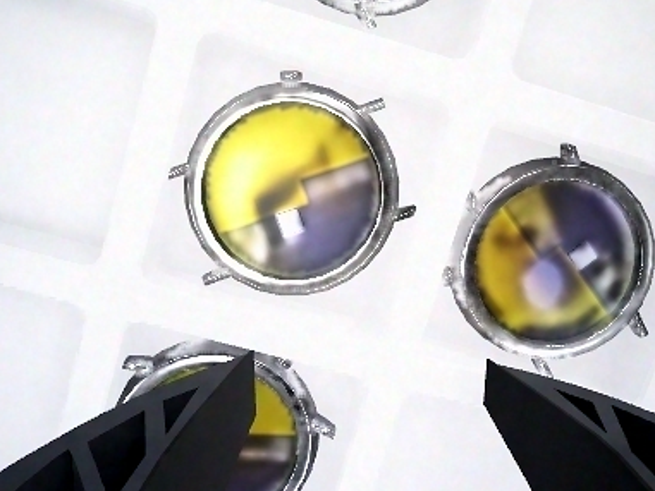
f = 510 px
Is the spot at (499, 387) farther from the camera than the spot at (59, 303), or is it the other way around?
The spot at (59, 303)
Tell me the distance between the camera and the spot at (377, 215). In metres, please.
0.132 m
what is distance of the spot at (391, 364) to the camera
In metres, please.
0.132 m
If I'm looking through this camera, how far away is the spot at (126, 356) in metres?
0.139 m
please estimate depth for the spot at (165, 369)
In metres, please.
0.135 m
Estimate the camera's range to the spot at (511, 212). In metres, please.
0.134 m
